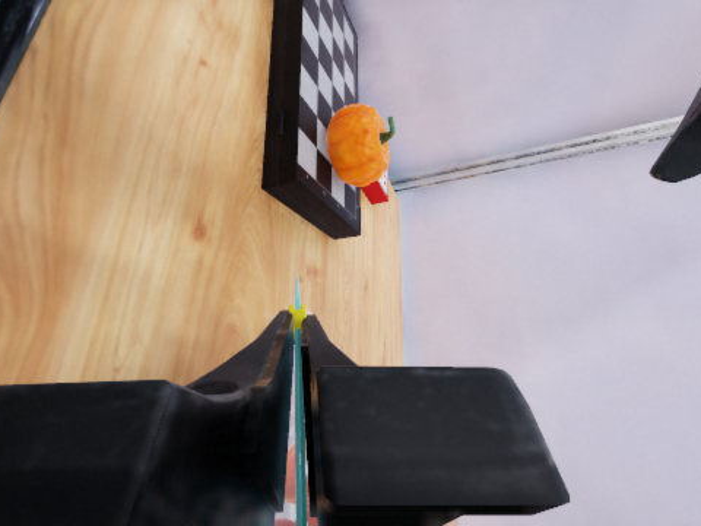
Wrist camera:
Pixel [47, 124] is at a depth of 13.7 centimeters.
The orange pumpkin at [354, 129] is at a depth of 32.0 centimeters.
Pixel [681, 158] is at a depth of 22.1 centimeters.
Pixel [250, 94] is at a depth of 29.3 centimeters.
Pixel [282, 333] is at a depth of 10.8 centimeters.
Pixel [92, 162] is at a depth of 15.5 centimeters.
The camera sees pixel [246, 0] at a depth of 30.1 centimeters.
